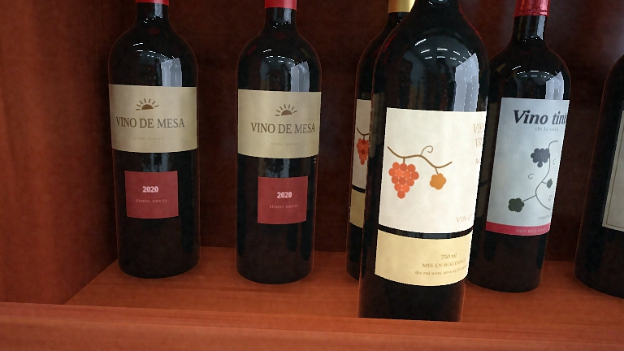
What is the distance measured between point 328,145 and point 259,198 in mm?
111

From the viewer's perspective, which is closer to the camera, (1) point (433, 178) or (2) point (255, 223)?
(1) point (433, 178)

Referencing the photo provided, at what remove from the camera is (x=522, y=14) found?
0.377m

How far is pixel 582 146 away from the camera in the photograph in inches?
17.96

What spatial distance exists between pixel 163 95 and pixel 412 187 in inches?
8.46

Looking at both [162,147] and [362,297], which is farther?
[162,147]

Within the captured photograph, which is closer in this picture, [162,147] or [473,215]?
[473,215]

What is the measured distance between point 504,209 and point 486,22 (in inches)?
7.11

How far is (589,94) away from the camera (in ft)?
1.461

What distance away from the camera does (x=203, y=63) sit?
0.443 metres

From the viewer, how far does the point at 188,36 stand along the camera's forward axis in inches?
17.25

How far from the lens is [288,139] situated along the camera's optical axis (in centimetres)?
37.0

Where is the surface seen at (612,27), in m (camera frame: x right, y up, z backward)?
(0.285, 0.141, -0.432)

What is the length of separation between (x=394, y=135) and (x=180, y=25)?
26.5 centimetres

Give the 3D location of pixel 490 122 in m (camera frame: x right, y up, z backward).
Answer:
(0.150, 0.045, -0.383)

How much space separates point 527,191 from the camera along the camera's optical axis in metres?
0.378

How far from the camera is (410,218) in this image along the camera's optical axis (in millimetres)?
281
